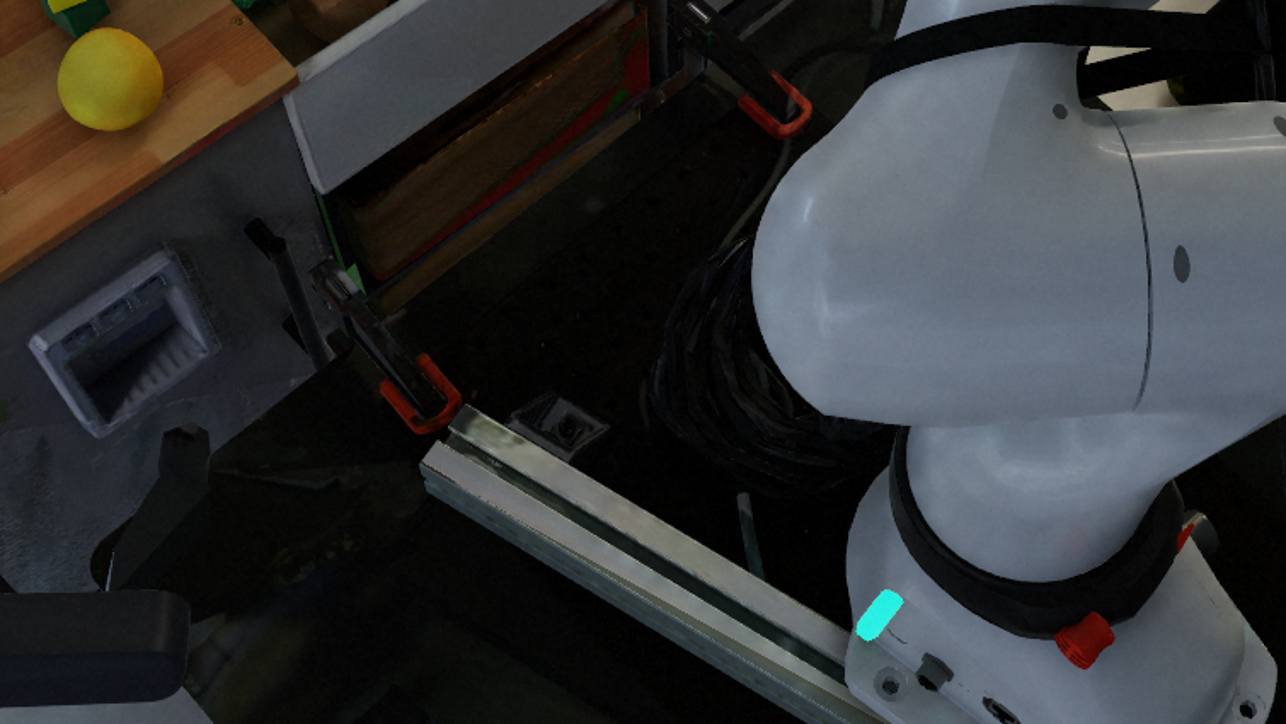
I'm about to grab the large yellow fruit. How wide is it?
0.07 m
